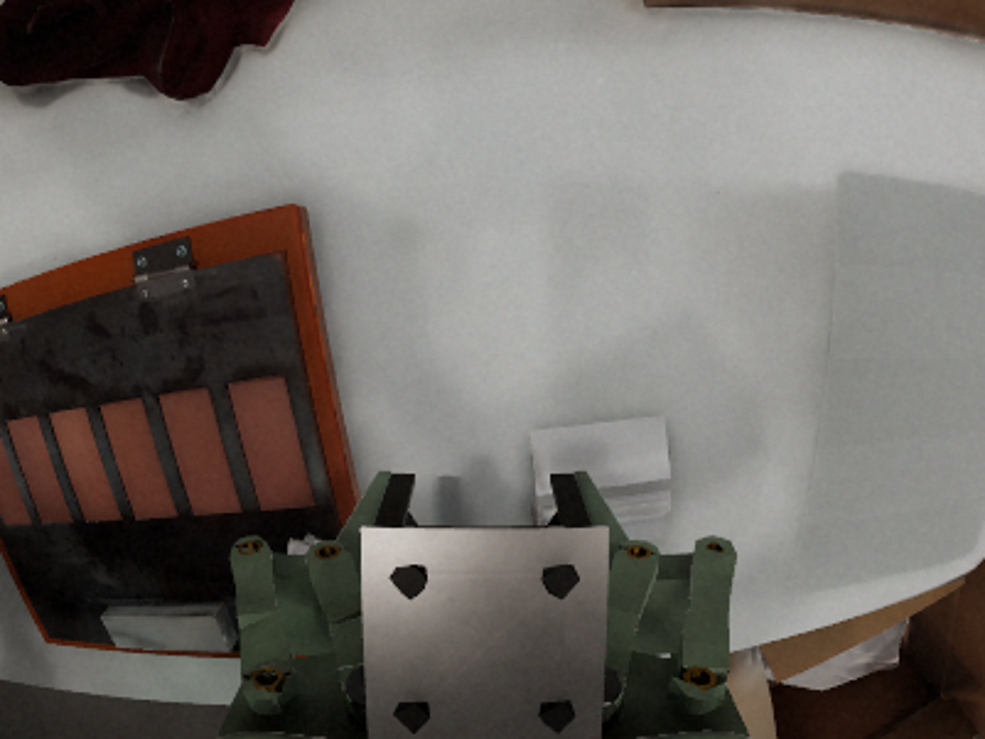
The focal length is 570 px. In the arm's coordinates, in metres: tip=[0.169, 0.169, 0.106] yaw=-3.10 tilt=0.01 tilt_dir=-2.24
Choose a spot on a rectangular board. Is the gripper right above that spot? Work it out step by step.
Rectangular board: at (160, 342)
Spot straight below the gripper: (480, 393)
Offset right in the picture ≈ -0.173 m
Offset up in the picture ≈ 0.035 m
Picture right, in the arm's axes = (cos(yaw), sin(yaw)) = (cos(-3.10), sin(-3.10)) = (-0.999, -0.042)
Picture up, in the arm's axes = (-sin(yaw), cos(yaw)) = (0.042, -0.999)
Move = offset right * picture right + offset up * picture up = -0.173 * (-0.999, -0.042) + 0.035 * (0.042, -0.999) = (0.174, -0.028) m
Goal = tip + move = (0.169, 0.169) + (0.174, -0.028) = (0.343, 0.141) m
Distance to move = sqrt(0.174^2 + (-0.028)^2) = 0.176 m
Lined up (within 0.02 m)? 0.176 >= 0.02, so no
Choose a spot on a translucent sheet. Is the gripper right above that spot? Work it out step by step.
Translucent sheet: at (929, 374)
Spot straight below the gripper: (480, 393)
Offset right in the picture ≈ 0.292 m
Offset up in the picture ≈ 0.015 m
Picture right, in the arm's axes = (cos(yaw), sin(yaw)) = (cos(-3.10), sin(-3.10)) = (-0.999, -0.042)
Picture up, in the arm's axes = (-sin(yaw), cos(yaw)) = (0.042, -0.999)
Move = offset right * picture right + offset up * picture up = 0.292 * (-0.999, -0.042) + 0.015 * (0.042, -0.999) = (-0.291, -0.027) m
Goal = tip + move = (0.169, 0.169) + (-0.291, -0.027) = (-0.122, 0.142) m
Distance to move = sqrt((-0.291)^2 + (-0.027)^2) = 0.292 m
Lined up (within 0.02 m)? 0.292 >= 0.02, so no
